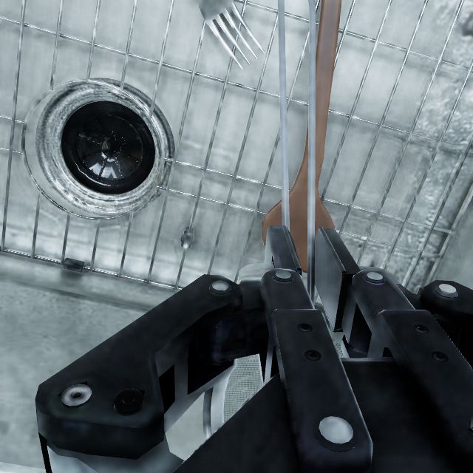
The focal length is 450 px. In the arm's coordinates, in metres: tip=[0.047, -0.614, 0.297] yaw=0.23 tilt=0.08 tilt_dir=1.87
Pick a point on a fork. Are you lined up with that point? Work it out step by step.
Fork: pixel (209, 7)
Where the gripper would land: (250, 149)
Error right in the picture ≈ -0.040 m
Error up in the picture ≈ 0.111 m
Picture right, in the arm's axes = (cos(yaw), sin(yaw)) = (cos(0.23), sin(0.23)) = (0.974, 0.228)
Picture up, in the arm's axes = (-sin(yaw), cos(yaw)) = (-0.228, 0.974)
Move = error right × picture right + error up × picture up = -0.040 × (0.974, 0.228) + 0.111 × (-0.228, 0.974) = (-0.064, 0.099) m
Target = tip + move = (0.047, -0.614) + (-0.064, 0.099) = (-0.017, -0.515) m
Length of the move = √((-0.064)² + 0.099²) = 0.118 m
Lined up (within 0.02 m)? 0.118 ≥ 0.02, so no
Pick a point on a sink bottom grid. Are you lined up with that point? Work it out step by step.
Sink bottom grid: pixel (185, 238)
Where the gripper would land: (250, 149)
Error right in the picture ≈ -0.058 m
Error up in the picture ≈ -0.079 m
Picture right, in the arm's axes = (cos(yaw), sin(yaw)) = (cos(0.23), sin(0.23)) = (0.974, 0.228)
Picture up, in the arm's axes = (-sin(yaw), cos(yaw)) = (-0.228, 0.974)
Move = error right × picture right + error up × picture up = -0.058 × (0.974, 0.228) + (-0.079) × (-0.228, 0.974) = (-0.038, -0.090) m
Target = tip + move = (0.047, -0.614) + (-0.038, -0.090) = (0.009, -0.704) m
Length of the move = √((-0.038)² + (-0.090)²) = 0.098 m
Lined up (within 0.02 m)? 0.098 ≥ 0.02, so no
